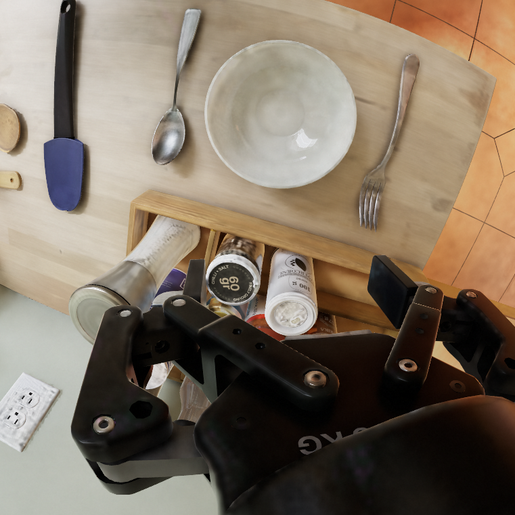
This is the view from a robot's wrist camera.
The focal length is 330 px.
Weighing the metal utensil at pixel (x=406, y=92) against the white spice shaker, the one closer to the hand is the white spice shaker.
Weighing the spatula at pixel (x=63, y=162) against the white bowl at pixel (x=259, y=118), the one closer to the hand is the white bowl.
Getting the fingertips onto the surface at (x=359, y=87) requires moving 4.4 inches to the right, 4.6 inches up and 7.4 inches forward.
